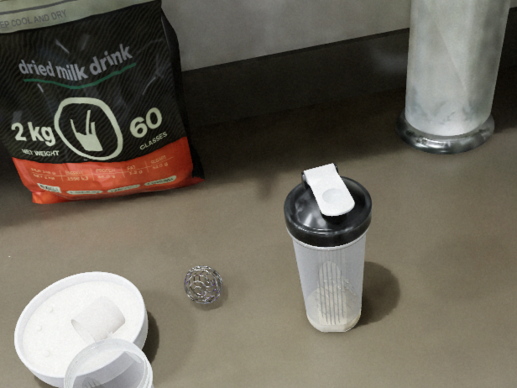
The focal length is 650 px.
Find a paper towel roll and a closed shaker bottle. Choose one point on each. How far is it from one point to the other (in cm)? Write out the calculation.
Paper towel roll: at (445, 79), depth ≈ 94.0 cm
Closed shaker bottle: at (329, 281), depth ≈ 74.7 cm
Difference across the image ≈ 35.3 cm
Depth difference = 94.0 - 74.7 = 19.3 cm
Straight-line distance = √(difference across the image² + depth difference²) = √(35.3² + 19.3²) = 40.2 cm
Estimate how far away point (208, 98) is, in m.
1.12
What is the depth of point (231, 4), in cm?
101.3
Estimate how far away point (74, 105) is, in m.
0.92
